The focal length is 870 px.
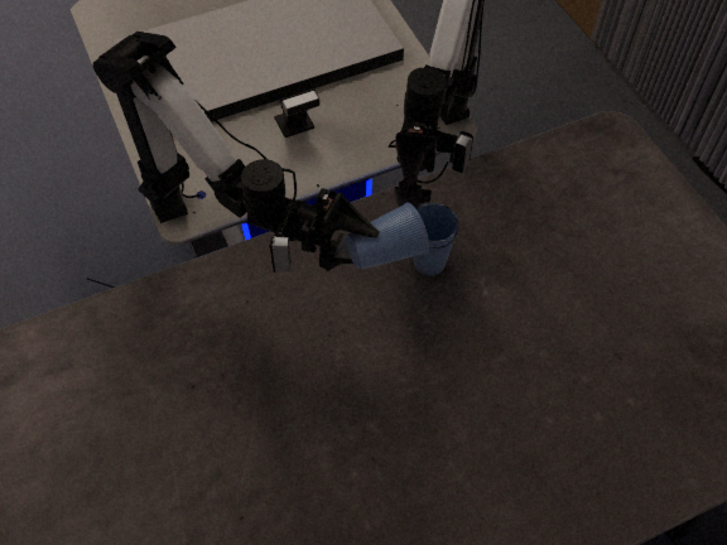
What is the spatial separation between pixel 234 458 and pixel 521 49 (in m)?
2.061

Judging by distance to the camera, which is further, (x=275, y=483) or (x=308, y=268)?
(x=308, y=268)

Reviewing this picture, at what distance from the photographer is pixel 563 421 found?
4.640 ft

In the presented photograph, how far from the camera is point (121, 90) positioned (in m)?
1.306

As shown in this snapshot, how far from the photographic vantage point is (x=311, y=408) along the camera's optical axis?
1.428 m

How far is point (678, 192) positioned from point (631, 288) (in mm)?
252

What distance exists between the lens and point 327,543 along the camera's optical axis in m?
1.305

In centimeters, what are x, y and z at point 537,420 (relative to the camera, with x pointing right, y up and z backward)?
(28.1, -24.0, -141.5)

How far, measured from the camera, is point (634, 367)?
1.469 metres

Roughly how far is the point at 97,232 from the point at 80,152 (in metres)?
0.333

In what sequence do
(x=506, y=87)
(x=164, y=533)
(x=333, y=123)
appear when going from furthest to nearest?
(x=506, y=87) → (x=333, y=123) → (x=164, y=533)

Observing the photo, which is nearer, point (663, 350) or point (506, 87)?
point (663, 350)

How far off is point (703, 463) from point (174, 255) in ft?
5.265

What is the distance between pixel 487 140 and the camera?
2755mm

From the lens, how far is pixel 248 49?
1833 mm

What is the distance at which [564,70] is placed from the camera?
2.930 m

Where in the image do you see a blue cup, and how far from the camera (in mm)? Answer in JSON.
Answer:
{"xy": [403, 232], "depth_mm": 1281}

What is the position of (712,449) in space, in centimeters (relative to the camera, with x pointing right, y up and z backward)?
(55.3, -28.1, -138.8)
